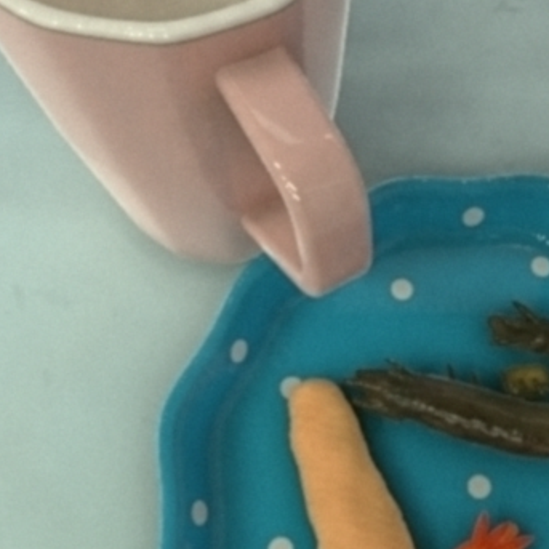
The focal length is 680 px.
**Find the depth of the dark brown shrimp at (444,399).**
193 mm

**Find the depth of the point at (149,450).**
214 mm

**Find the depth of the point at (196,332).**
229 mm

**Find the depth of the point at (66,76).**
149 mm

